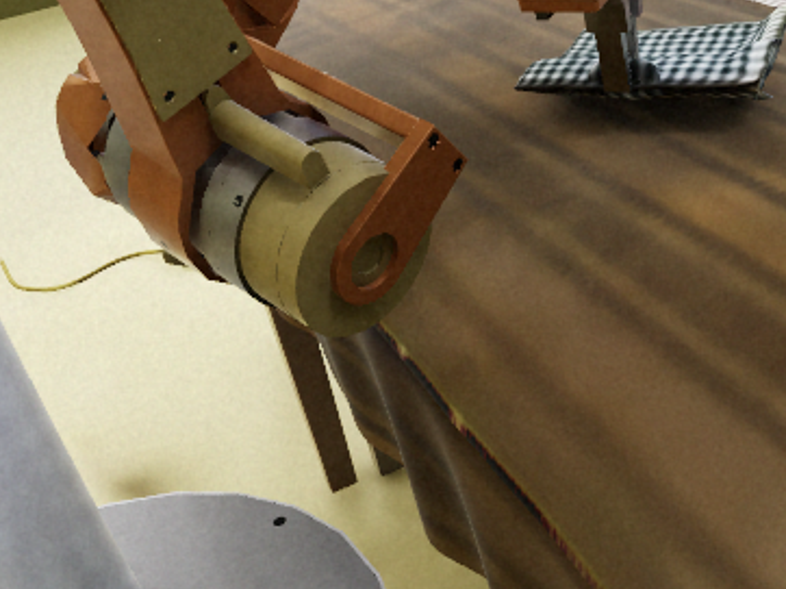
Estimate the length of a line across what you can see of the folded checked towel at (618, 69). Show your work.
True size ≈ 16.2 cm
Edge pixels: (517, 82), (779, 51)
Size in the image = √((779 − 517)² + (82 − 51)²) = 264 px
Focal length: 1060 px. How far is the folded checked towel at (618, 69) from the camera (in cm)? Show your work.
Distance from the camera = focal length × true size ÷ size in the image = 1060 × 16.2 ÷ 264 = 65.0 cm
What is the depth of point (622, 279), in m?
0.503
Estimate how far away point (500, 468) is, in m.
0.400
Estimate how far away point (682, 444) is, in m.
0.394
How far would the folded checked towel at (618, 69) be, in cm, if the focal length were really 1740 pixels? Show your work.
Distance from the camera = focal length × true size ÷ size in the image = 1740 × 16.2 ÷ 264 = 106.8 cm
